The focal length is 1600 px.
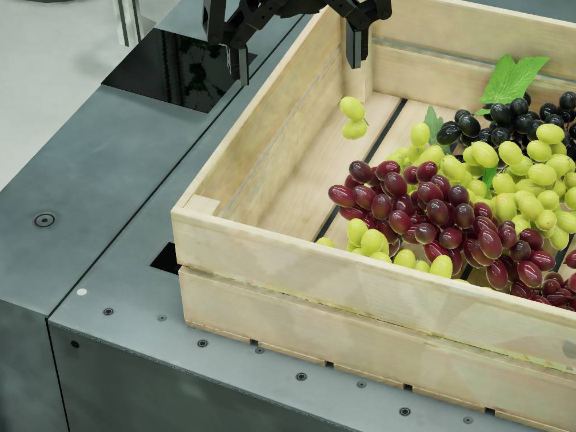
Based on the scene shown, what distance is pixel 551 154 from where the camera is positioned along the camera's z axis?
1493 mm

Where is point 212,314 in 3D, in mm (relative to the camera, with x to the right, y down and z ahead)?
(-68, 88, 1430)

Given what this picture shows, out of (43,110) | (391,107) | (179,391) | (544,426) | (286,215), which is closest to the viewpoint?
(544,426)

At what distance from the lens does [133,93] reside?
67.68 inches

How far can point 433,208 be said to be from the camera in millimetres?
1380

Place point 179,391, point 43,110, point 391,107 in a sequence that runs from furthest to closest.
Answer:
point 43,110 > point 391,107 > point 179,391

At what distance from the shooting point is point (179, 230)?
137.5 centimetres

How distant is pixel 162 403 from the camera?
1471 mm

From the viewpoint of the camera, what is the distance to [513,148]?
1.438m

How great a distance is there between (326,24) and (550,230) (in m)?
0.320

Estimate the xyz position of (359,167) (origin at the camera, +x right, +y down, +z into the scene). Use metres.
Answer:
(0.063, -0.043, 1.414)

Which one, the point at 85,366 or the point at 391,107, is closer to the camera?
the point at 85,366

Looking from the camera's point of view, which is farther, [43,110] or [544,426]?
[43,110]

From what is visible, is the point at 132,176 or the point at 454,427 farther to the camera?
the point at 132,176

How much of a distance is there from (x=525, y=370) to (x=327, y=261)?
0.605ft

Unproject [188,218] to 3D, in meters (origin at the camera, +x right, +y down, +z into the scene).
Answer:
(-0.084, 0.002, 1.359)

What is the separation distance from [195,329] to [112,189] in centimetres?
21.9

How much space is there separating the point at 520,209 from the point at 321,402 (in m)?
0.244

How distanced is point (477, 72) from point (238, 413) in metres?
0.440

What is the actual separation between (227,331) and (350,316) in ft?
0.439

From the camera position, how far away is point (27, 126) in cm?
244.6

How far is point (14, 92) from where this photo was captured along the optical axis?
98.80 inches

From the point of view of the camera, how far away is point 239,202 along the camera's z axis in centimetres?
148.4
